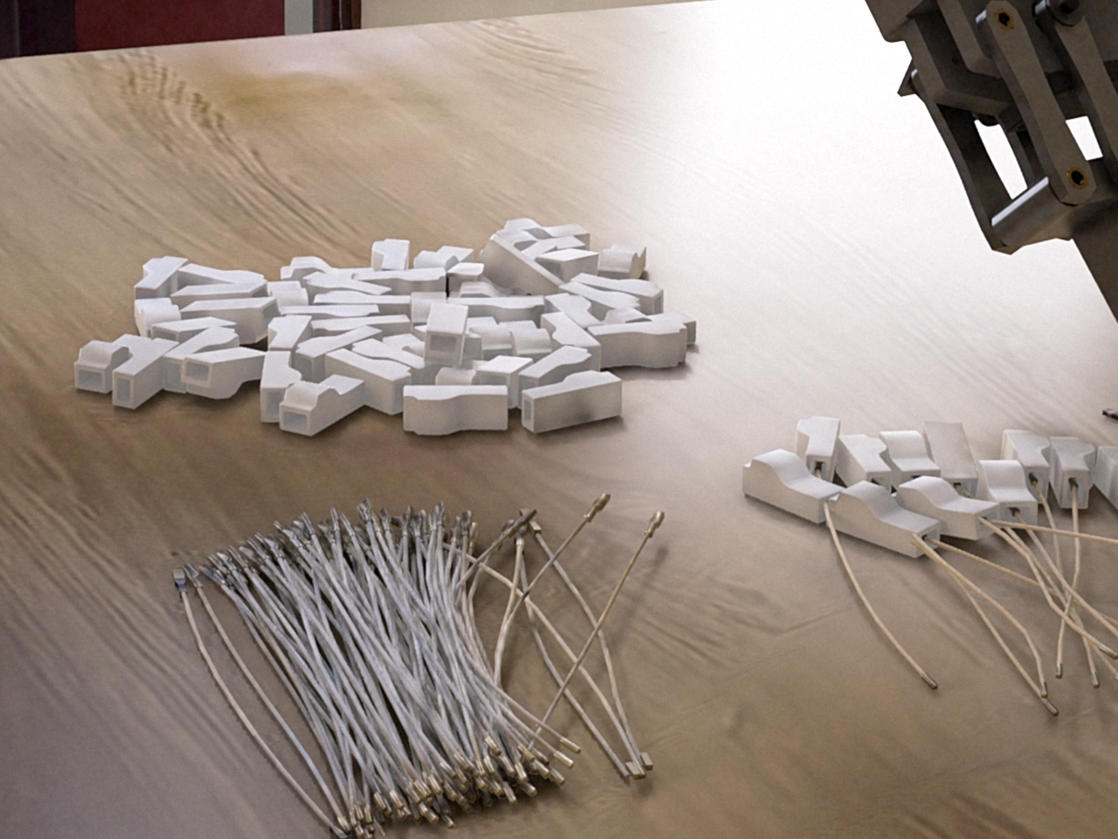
Prompt: Along the viewing direction, how far away is the white wired connector at [795, 489], in centimeters? Digits only.
Response: 78.4

Prompt: Along the viewing direction, how far away is the loose white connector at [438, 349], in centimeters? Digits only.
Response: 84.9

Prompt: Along the viewing direction, how far away is the white connector at [576, 405], in centimeters? Digits only.
Response: 83.8

Prompt: Estimate the physical length of the white connector at [576, 405] from the picture. Measure in centimeters. Digits only.
Response: 2.7

Prompt: What's the actual width across the white connector at [576, 405], in centimeters? Digits only.
Response: 1.3

